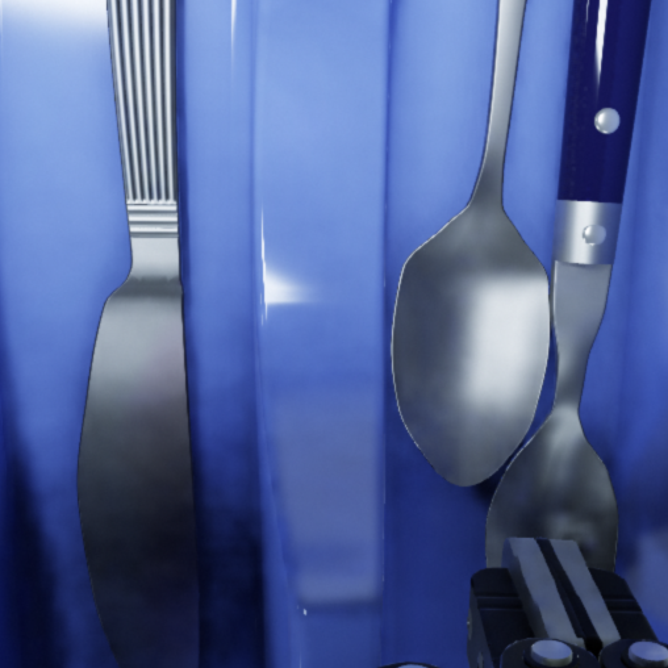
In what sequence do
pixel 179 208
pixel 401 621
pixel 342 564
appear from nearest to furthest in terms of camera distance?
1. pixel 342 564
2. pixel 179 208
3. pixel 401 621

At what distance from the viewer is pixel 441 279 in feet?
0.578

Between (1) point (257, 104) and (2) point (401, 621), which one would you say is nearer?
(1) point (257, 104)

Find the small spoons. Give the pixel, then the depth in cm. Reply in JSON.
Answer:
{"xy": [606, 84], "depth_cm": 16.4}

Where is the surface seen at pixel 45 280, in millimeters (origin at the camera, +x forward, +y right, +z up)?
(173, -50, 9)

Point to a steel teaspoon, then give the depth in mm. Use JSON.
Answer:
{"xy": [459, 406], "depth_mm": 176}

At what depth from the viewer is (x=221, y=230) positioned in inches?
6.86

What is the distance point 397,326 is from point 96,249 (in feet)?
0.177

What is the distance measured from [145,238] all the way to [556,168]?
0.241ft

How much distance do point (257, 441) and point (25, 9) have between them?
8.2 cm

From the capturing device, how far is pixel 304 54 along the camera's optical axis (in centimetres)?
16.3

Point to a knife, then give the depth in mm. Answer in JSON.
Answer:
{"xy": [130, 401], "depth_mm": 174}

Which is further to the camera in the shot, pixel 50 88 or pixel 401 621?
pixel 401 621

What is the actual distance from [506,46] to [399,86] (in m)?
0.019

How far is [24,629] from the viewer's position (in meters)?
0.184

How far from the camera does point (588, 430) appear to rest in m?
0.187

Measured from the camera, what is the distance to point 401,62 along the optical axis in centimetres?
17.1

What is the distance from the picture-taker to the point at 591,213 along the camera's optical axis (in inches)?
6.60

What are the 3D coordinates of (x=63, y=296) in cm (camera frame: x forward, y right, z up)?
(17.4, -4.7, 0.6)

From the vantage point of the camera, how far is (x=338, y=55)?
16.4cm
